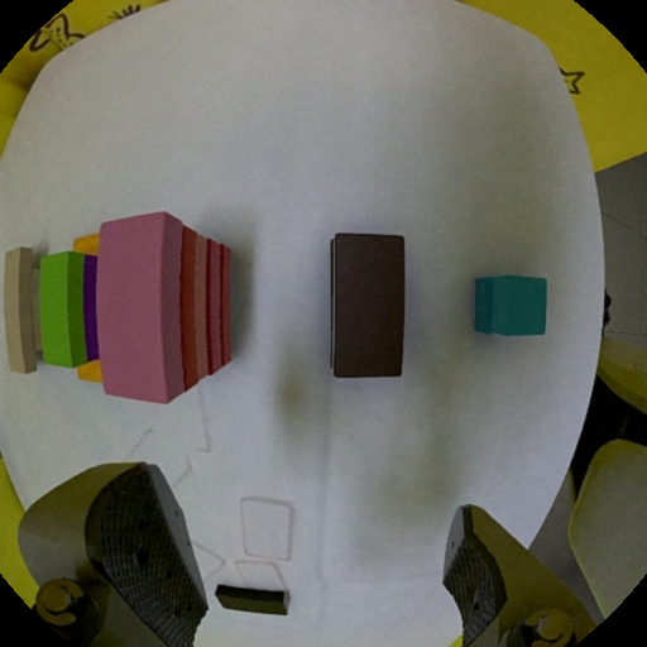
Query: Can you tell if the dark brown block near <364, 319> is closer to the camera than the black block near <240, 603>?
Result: yep
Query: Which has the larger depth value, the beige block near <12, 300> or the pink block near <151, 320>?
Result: beige block
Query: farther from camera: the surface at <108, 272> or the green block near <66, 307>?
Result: green block near <66, 307>
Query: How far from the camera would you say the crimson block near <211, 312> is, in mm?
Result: 114
